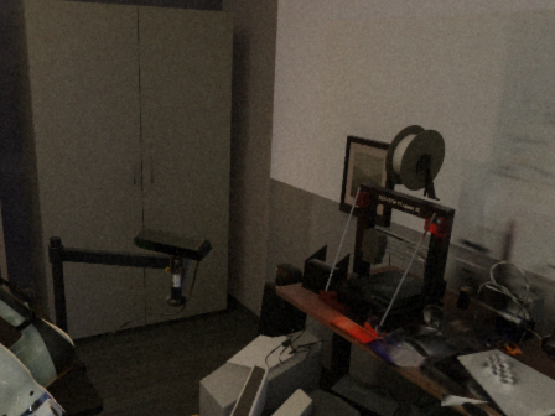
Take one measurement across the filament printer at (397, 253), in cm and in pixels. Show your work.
Physical span: about 47.1 cm
Edge pixels: (370, 331), (417, 197)
Apparent span = sqrt((417 - 370)^2 + (331 - 197)^2) = 142 px
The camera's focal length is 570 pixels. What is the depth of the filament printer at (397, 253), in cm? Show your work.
Distance from the camera = focal length * physical span / apparent span = 570 * 47.1 / 142 = 189.1 cm
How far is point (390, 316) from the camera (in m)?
1.840
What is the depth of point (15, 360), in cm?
91.3
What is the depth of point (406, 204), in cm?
192.4
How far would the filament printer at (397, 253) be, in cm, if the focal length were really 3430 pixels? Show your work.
Distance from the camera = focal length * physical span / apparent span = 3430 * 47.1 / 142 = 1137.7 cm
